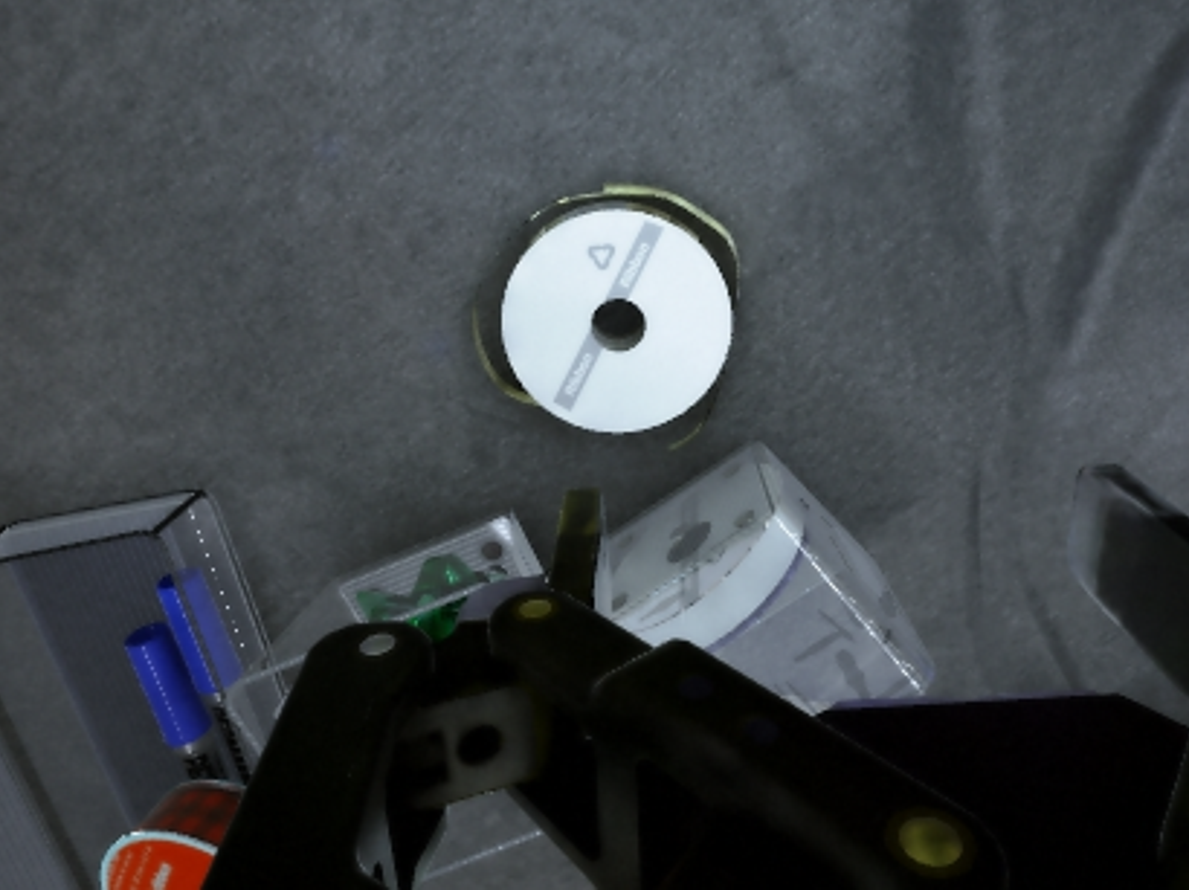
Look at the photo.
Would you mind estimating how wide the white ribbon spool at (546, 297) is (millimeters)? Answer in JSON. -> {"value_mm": 85}
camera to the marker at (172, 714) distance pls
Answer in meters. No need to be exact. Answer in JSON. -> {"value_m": 0.33}
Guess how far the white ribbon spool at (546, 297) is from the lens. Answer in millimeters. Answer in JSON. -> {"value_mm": 302}
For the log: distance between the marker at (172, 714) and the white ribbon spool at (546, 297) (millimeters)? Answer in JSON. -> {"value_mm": 220}
